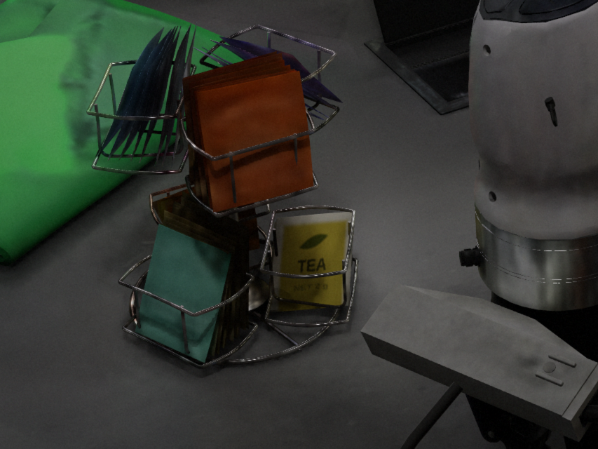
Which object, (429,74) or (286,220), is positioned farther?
(429,74)

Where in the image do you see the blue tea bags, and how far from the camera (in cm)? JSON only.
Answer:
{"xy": [144, 100], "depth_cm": 144.8}

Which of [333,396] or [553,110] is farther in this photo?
[333,396]

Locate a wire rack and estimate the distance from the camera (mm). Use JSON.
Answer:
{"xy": [261, 287], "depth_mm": 1542}

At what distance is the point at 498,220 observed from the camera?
115.8cm

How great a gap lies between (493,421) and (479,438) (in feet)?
0.364

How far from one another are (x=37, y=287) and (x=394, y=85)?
14.25 inches

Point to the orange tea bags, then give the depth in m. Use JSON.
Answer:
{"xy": [259, 68], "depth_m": 1.390}

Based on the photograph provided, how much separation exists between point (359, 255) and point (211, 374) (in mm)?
163

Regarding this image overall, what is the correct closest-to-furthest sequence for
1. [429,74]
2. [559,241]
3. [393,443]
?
[559,241]
[393,443]
[429,74]

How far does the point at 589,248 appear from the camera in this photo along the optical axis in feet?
3.777

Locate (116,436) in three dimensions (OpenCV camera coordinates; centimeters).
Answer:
(-11.7, 13.6, 142.8)

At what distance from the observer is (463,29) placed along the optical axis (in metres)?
1.845

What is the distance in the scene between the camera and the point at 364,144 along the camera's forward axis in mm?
1699

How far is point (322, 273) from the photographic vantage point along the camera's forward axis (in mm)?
1520

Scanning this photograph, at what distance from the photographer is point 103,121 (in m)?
1.700

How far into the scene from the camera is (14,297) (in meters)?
1.562

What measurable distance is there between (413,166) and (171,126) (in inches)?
10.72

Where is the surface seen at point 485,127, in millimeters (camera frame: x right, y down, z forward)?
(95, -49, 1132)

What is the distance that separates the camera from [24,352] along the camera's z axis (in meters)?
1.509
